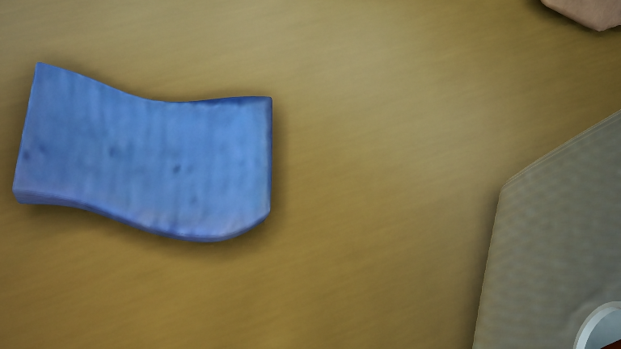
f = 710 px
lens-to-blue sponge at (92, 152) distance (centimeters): 30.1
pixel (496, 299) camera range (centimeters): 30.6
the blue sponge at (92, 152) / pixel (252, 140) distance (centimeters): 6.9
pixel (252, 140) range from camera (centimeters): 31.6
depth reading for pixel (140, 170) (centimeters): 30.5
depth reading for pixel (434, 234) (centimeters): 34.2
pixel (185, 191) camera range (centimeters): 30.5
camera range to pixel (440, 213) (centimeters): 34.6
